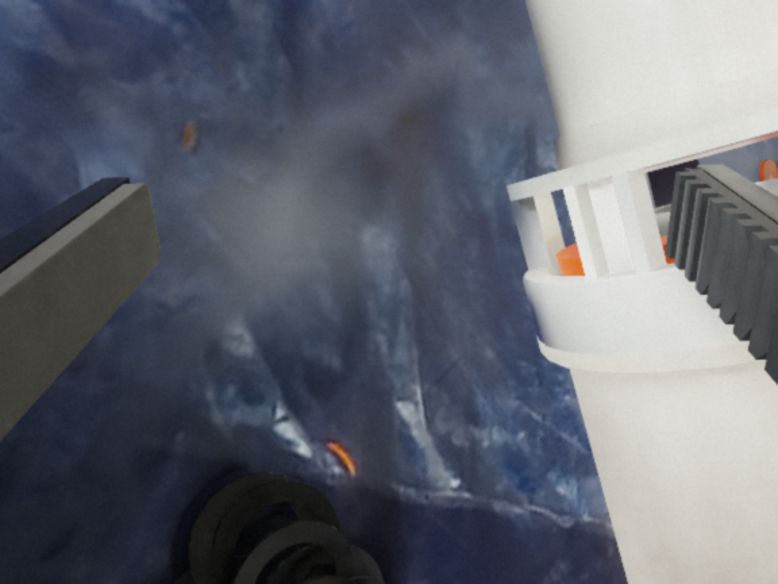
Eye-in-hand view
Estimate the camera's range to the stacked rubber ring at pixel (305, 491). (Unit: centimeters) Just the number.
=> 34.9
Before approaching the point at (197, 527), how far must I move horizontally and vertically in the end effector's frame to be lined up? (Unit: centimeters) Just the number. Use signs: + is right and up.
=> -10.4, -20.3
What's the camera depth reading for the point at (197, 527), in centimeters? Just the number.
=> 32.3
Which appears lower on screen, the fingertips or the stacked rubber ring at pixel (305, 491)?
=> the stacked rubber ring at pixel (305, 491)
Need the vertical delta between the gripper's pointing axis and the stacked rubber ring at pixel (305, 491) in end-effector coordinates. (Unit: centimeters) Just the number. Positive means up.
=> -20.5
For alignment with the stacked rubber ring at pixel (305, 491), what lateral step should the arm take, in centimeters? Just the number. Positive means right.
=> -5.8
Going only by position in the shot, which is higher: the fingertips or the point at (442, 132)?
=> the point at (442, 132)
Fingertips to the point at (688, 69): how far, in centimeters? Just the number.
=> 5.6
